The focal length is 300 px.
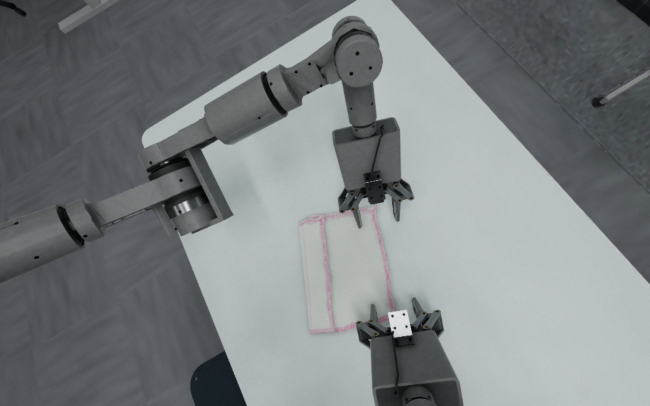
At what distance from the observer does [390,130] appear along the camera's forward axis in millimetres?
427

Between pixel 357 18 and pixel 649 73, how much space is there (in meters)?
1.62

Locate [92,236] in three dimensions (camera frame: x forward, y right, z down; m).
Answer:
(0.355, -0.278, 0.040)

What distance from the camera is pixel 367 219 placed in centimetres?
60.3

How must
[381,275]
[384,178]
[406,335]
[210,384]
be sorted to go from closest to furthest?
[406,335] → [384,178] → [381,275] → [210,384]

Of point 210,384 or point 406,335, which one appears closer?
point 406,335

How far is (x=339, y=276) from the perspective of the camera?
0.58 metres

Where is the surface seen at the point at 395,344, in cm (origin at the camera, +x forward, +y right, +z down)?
(40.1, 9.5, 19.1)

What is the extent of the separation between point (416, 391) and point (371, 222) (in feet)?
1.05

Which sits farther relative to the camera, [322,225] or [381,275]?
[322,225]

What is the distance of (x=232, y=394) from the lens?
3.409 feet

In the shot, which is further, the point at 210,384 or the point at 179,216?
the point at 210,384

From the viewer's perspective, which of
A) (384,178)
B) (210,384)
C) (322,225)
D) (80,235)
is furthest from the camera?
(210,384)

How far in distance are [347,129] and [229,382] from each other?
3.371ft

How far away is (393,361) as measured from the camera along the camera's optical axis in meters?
0.37

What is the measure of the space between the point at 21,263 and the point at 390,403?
435mm

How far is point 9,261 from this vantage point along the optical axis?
31.2cm

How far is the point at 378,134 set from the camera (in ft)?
1.40

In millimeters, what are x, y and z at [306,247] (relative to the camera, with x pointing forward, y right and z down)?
(609, -37, 91)

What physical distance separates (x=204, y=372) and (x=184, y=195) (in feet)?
3.15

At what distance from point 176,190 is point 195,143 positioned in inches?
2.60

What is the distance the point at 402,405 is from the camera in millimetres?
341

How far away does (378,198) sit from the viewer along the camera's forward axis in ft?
1.53
